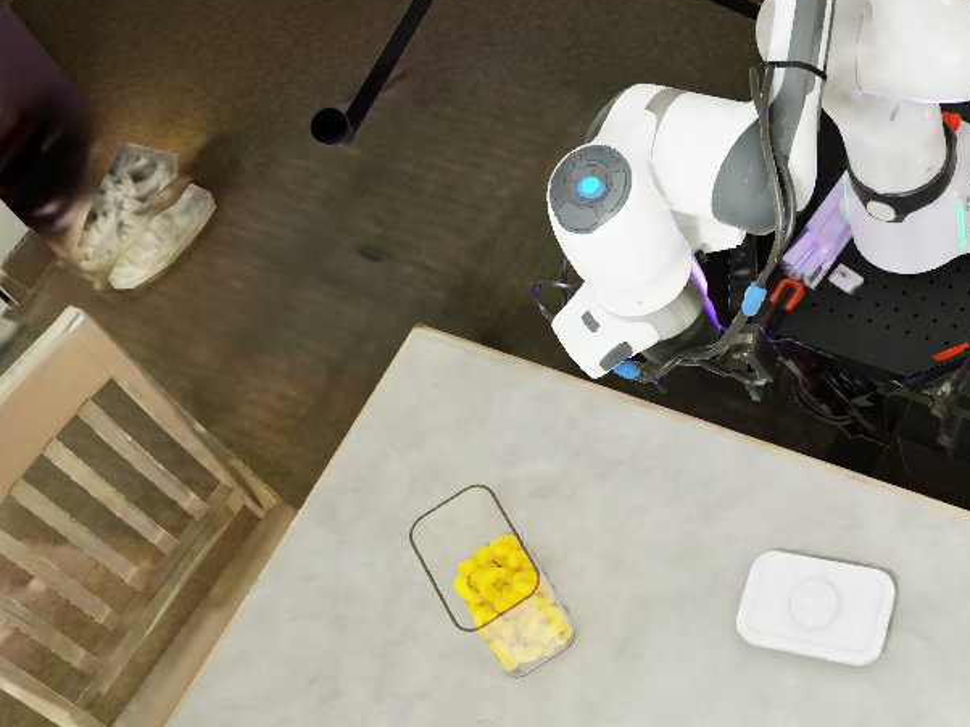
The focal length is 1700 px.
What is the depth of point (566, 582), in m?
1.915
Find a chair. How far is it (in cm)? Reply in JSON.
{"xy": [23, 416], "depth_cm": 209.3}
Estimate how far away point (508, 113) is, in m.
3.352
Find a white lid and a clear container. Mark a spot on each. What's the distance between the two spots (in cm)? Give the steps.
White lid: pixel (816, 600), depth ≈ 179.2 cm
Clear container: pixel (522, 647), depth ≈ 181.1 cm
Difference across the image ≈ 31.6 cm
Depth difference = 181.1 - 179.2 = 1.9 cm
Distance = sqrt(difference across the image^2 + depth difference^2) = sqrt(31.6^2 + 1.9^2) = 31.7 cm
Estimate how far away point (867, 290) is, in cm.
203.8
